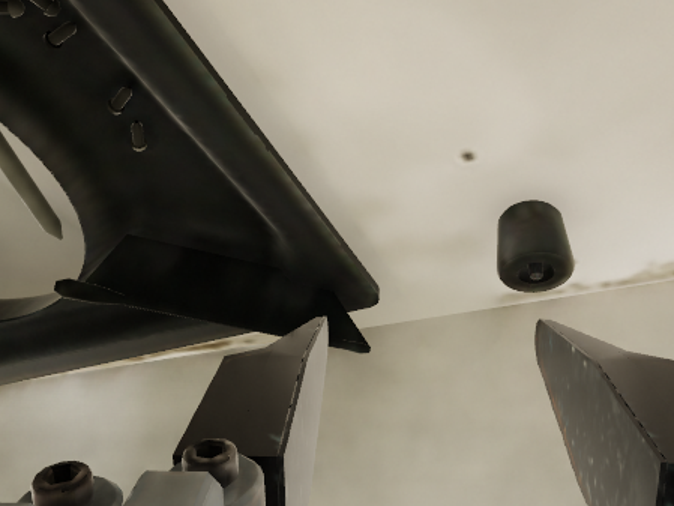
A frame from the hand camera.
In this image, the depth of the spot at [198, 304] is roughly 0.203 m.
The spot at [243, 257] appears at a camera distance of 0.223 m.
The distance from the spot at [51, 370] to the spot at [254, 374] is 0.209 m.
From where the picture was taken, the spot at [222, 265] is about 0.212 m away.
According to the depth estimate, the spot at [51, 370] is 0.276 m from the camera.
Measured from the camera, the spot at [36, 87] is 0.162 m away.
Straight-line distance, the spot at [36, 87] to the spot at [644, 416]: 0.143 m.
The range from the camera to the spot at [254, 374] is 0.095 m.
